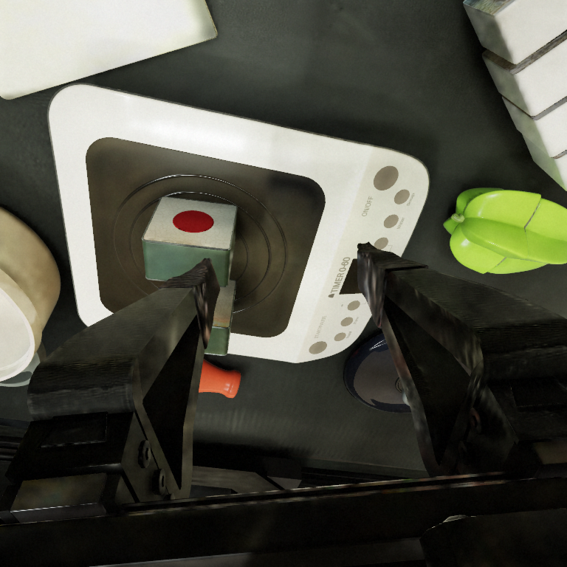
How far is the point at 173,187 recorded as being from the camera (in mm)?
199

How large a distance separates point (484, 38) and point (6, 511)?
22.2 centimetres

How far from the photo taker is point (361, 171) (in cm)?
19.4

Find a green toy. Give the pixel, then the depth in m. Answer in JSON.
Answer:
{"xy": [499, 212], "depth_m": 0.211}

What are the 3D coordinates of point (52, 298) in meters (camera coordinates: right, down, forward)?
(-0.144, 0.009, 0.257)

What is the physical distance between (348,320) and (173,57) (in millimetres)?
176

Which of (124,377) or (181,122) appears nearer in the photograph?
(124,377)

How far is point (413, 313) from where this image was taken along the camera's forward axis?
111mm

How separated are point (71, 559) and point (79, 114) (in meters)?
0.172

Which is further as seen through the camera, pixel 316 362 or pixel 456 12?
pixel 316 362

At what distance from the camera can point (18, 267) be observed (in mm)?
226

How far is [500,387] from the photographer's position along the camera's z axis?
0.079m

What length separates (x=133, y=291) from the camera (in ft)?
0.796

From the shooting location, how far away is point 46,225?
253mm

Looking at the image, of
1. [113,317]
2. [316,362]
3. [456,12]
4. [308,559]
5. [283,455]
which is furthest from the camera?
[283,455]

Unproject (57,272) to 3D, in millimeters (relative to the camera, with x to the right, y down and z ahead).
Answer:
(-143, -7, 262)

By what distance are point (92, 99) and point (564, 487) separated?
7.77 inches

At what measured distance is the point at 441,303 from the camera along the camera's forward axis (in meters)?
0.096
